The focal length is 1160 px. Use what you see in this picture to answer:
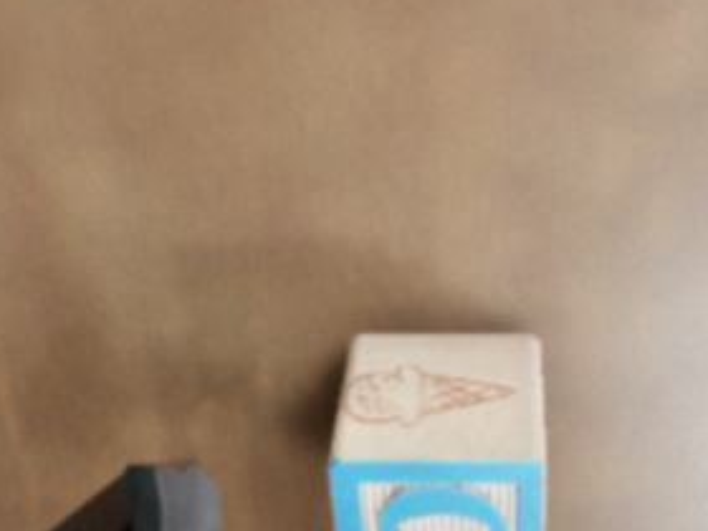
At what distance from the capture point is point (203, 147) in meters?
0.169

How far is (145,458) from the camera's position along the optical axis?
0.203m

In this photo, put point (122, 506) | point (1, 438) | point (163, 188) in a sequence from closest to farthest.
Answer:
point (122, 506) → point (163, 188) → point (1, 438)

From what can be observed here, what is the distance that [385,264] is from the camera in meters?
0.177

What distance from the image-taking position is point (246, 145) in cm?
16.8

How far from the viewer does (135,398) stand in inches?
7.72

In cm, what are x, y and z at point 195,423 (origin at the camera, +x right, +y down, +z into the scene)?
(-2.6, 2.6, 19.8)

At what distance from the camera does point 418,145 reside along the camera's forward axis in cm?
16.5

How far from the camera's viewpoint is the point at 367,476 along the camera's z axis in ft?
0.525

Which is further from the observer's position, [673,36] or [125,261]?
[125,261]

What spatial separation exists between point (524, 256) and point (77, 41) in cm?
7.0

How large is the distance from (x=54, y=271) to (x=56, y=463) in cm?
4.0

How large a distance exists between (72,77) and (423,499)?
7.6cm

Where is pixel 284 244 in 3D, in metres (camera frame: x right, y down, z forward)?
(-0.010, -0.003, 0.176)

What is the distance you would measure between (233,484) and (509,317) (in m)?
0.060

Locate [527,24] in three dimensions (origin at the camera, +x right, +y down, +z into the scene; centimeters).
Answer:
(2.3, -3.2, 15.3)

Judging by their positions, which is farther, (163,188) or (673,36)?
(163,188)

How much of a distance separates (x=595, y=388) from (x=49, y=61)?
9.7 cm

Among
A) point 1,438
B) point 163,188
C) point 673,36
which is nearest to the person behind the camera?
point 673,36

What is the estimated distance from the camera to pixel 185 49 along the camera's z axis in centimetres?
16.1

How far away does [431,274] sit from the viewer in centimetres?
17.7

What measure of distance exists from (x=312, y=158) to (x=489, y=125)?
0.026m

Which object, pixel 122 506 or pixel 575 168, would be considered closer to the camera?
pixel 122 506
